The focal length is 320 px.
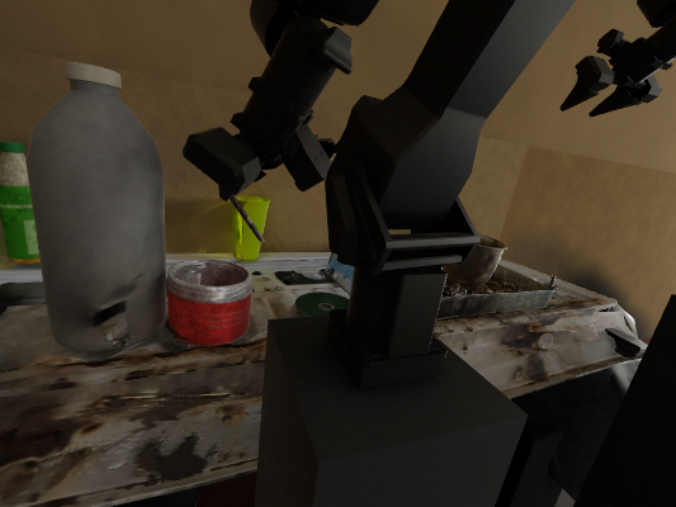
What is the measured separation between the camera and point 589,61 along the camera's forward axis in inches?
24.19

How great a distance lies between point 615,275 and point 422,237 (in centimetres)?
179.9

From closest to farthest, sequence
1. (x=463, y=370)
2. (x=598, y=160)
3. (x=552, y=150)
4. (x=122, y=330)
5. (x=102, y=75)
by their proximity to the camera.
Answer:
1. (x=463, y=370)
2. (x=102, y=75)
3. (x=122, y=330)
4. (x=552, y=150)
5. (x=598, y=160)

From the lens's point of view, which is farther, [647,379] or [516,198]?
[516,198]

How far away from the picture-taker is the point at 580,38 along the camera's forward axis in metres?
0.967

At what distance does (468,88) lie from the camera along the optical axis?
0.160 m

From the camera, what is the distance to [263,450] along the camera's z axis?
0.294m

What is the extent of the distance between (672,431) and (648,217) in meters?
1.329

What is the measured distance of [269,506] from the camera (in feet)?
0.867

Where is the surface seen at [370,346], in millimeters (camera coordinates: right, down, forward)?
(21, 60, 210)

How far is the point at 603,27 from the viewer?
38.95 inches

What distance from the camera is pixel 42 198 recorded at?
291 mm

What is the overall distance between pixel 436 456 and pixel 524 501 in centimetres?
140.8

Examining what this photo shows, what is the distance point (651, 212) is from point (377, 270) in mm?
1848

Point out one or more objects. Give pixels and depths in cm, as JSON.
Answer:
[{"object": "dark angular protrusion", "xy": [630, 344], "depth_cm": 68.6}, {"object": "red jar", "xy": [212, 320], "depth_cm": 36.9}, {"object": "grey plastic bottle", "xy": [113, 178], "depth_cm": 30.0}, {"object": "tray", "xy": [529, 298], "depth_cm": 63.1}]

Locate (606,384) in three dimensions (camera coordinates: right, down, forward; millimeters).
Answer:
(862, 423, 1080)

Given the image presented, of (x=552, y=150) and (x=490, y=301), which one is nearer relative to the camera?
(x=490, y=301)

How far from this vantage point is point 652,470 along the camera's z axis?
0.538 meters
